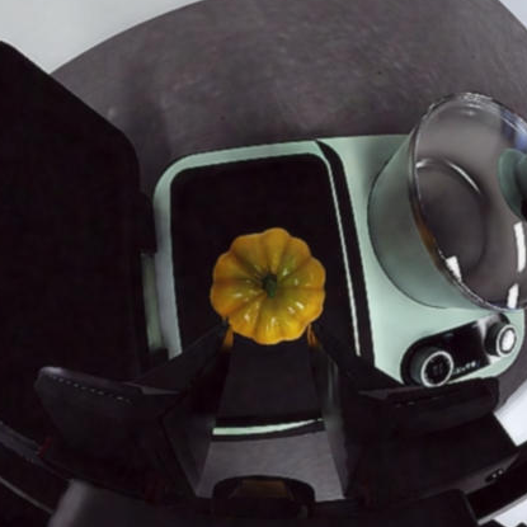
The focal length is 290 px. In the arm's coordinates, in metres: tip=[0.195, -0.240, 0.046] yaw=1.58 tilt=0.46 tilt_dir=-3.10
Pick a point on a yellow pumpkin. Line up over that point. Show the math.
Yellow pumpkin: pixel (277, 307)
Going straight down, the gripper lands at: (272, 322)
Error right in the picture ≈ 0.003 m
Error up in the picture ≈ 0.009 m
Picture right, in the arm's axes = (cos(yaw), sin(yaw)) = (cos(1.58), sin(1.58)) = (-0.009, 1.000)
Picture up, in the arm's axes = (-sin(yaw), cos(yaw)) = (-1.000, -0.009)
Move = error right × picture right + error up × picture up = 0.003 × (-0.009, 1.000) + 0.009 × (-1.000, -0.009) = (-0.009, 0.003) m
Goal = tip + move = (0.195, -0.240) + (-0.009, 0.003) = (0.186, -0.237) m
Distance to move = √((-0.009)² + 0.003²) = 0.009 m
Lined up before moving (within 0.02 m)? 0.009 < 0.02, so yes
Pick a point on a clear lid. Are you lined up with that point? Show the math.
Clear lid: pixel (495, 263)
Going straight down, the gripper lands at: (272, 322)
Error right in the picture ≈ 0.126 m
Error up in the picture ≈ 0.030 m
Picture right, in the arm's axes = (cos(yaw), sin(yaw)) = (cos(1.58), sin(1.58)) = (-0.009, 1.000)
Picture up, in the arm's axes = (-sin(yaw), cos(yaw)) = (-1.000, -0.009)
Move = error right × picture right + error up × picture up = 0.126 × (-0.009, 1.000) + 0.030 × (-1.000, -0.009) = (-0.031, 0.126) m
Goal = tip + move = (0.195, -0.240) + (-0.031, 0.126) = (0.164, -0.114) m
Distance to move = √((-0.031)² + 0.126²) = 0.130 m
Lined up (within 0.02 m)? 0.130 ≥ 0.02, so no
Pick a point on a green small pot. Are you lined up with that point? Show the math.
Green small pot: pixel (418, 277)
Going straight down, the gripper lands at: (272, 322)
Error right in the picture ≈ 0.098 m
Error up in the picture ≈ 0.027 m
Picture right, in the arm's axes = (cos(yaw), sin(yaw)) = (cos(1.58), sin(1.58)) = (-0.009, 1.000)
Picture up, in the arm's axes = (-sin(yaw), cos(yaw)) = (-1.000, -0.009)
Move = error right × picture right + error up × picture up = 0.098 × (-0.009, 1.000) + 0.027 × (-1.000, -0.009) = (-0.028, 0.098) m
Goal = tip + move = (0.195, -0.240) + (-0.028, 0.098) = (0.167, -0.142) m
Distance to move = √((-0.028)² + 0.098²) = 0.102 m
Lined up (within 0.02 m)? 0.102 ≥ 0.02, so no
